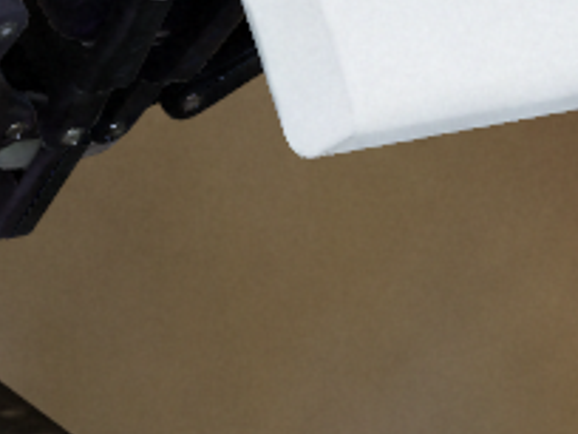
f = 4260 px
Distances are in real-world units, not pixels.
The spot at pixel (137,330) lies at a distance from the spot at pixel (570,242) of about 0.3 m.
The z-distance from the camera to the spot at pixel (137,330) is 1.6 m.
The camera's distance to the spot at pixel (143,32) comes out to 0.9 m.
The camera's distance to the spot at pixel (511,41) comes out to 0.8 m.
